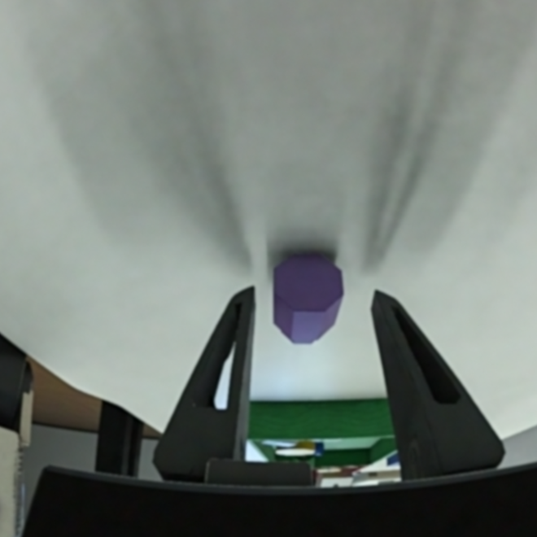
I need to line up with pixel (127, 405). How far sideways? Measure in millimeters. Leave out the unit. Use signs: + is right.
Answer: -167
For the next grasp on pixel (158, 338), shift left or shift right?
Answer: left
